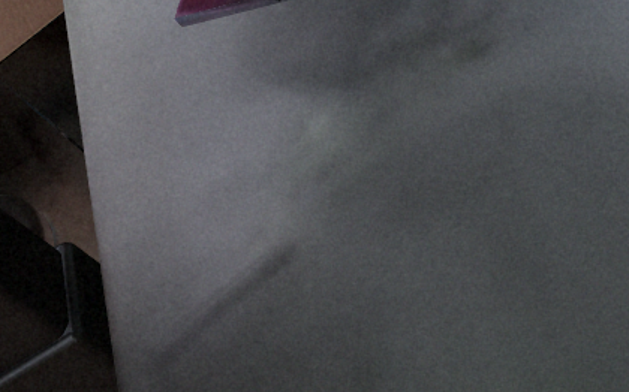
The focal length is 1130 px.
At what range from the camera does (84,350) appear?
0.941 metres

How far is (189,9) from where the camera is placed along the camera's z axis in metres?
0.666

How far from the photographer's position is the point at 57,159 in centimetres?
218.6

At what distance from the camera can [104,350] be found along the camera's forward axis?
3.131 feet

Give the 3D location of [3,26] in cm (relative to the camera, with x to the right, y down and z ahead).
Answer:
(-33.7, -18.4, 123.6)

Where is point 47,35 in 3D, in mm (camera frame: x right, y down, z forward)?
(-322, -194, 1374)

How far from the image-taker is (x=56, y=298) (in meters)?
0.944

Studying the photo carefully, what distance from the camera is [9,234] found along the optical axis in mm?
934

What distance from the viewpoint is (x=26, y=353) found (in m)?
0.941

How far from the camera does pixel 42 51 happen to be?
1386mm

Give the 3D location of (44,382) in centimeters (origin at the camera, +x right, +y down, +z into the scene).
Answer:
(-23.0, 15.9, 95.7)

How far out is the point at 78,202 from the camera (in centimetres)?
207.9
